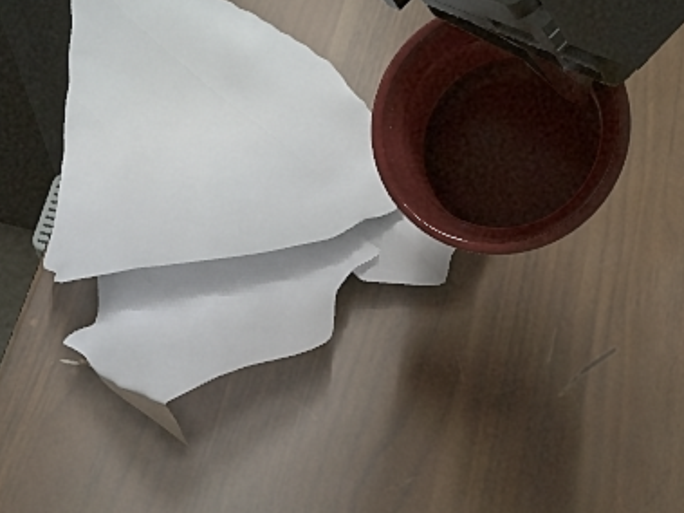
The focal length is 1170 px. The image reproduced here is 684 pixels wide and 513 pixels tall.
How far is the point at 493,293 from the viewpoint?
22.99 inches

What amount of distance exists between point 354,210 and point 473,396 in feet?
0.35

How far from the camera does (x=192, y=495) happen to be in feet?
1.75

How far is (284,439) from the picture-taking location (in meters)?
0.55

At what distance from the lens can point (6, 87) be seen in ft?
3.84

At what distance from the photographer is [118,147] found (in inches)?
23.36

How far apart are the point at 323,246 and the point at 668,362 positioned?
177 mm

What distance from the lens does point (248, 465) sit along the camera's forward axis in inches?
21.34

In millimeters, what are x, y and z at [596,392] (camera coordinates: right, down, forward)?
(122, 65, 567)

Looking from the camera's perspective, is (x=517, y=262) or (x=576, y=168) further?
(x=517, y=262)

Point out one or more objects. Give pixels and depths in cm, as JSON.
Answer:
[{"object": "white napkin", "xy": [237, 183], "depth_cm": 57.1}]

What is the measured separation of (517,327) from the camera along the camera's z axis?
0.58m

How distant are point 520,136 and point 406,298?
12.2 cm

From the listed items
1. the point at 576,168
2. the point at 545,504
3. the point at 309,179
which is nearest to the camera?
the point at 576,168

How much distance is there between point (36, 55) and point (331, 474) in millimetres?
765

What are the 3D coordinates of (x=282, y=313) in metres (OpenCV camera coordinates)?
(-0.028, 0.026, 0.543)

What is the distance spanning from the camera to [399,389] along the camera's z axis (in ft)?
1.84

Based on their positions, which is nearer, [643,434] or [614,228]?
[643,434]
